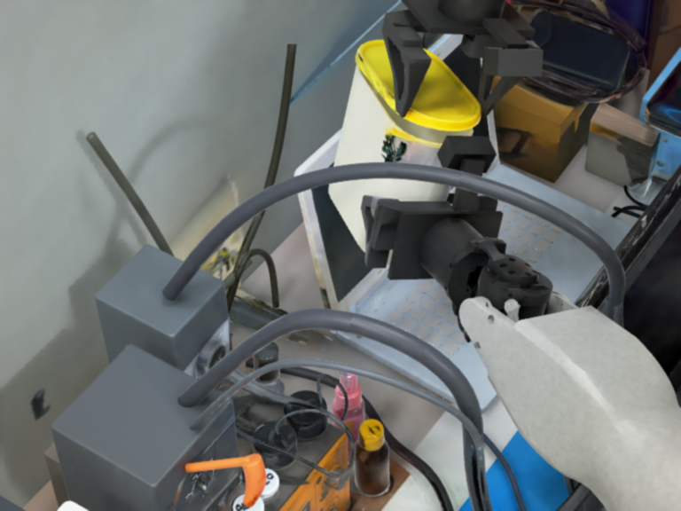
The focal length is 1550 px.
What is the depth value of the spot at pixel column 434, row 146 in m?

About 1.39 m from the camera.

When you look at this photo, can you tell me which of the two, the spot at pixel column 666, row 98 or the thick grey hose @ column 199, row 252, is positioned farther away from the camera that took it?

Farther: the spot at pixel column 666, row 98

Estimate the distance between the camera and the spot at pixel column 550, row 196. In m, please.

Roughly 1.86 m.

how far away is the spot at pixel column 598, row 14 from the camera in this shot
In m, please.

The depth is 1.95 m.

distance camera the spot at pixel column 373, row 124
In m, please.

Around 1.44 m.

For this image, determine the depth of the spot at pixel column 622, row 117. In m, please.

That's 1.85 m.

What's the camera's distance to the spot at pixel column 594, row 63 in m?

The depth is 1.87 m.

Between the spot at pixel column 598, row 14 and the thick grey hose @ column 199, row 252, how far is it in m?

They're about 0.79 m apart.

